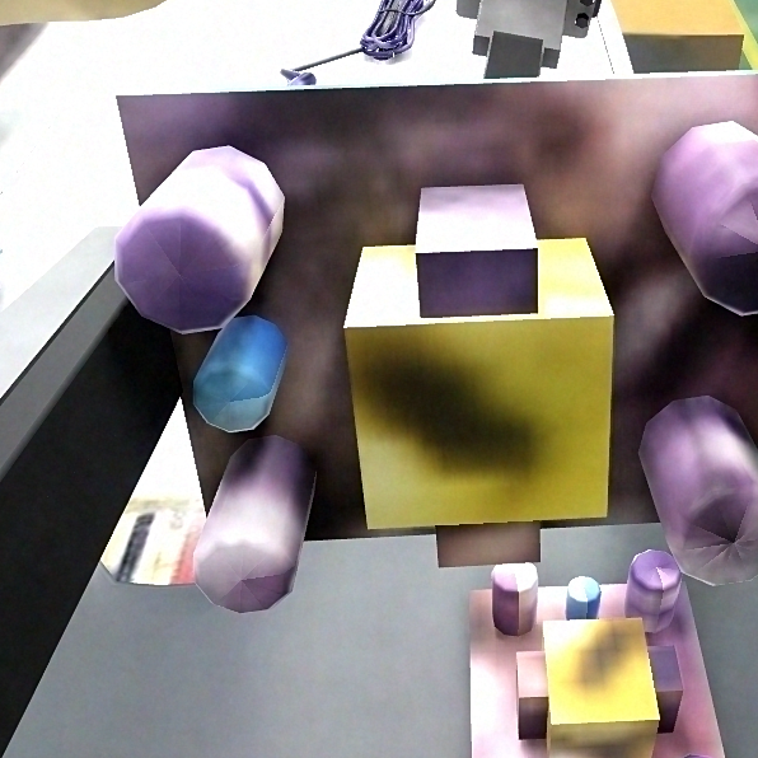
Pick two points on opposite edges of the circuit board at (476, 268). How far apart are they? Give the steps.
Real span ≈ 3.7 cm
Edges: (470, 80), (486, 565)
Apparent span = √((486 − 470)² + (565 − 80)²) = 485 px
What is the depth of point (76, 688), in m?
0.167
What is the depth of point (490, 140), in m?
0.071
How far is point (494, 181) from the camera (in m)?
0.073
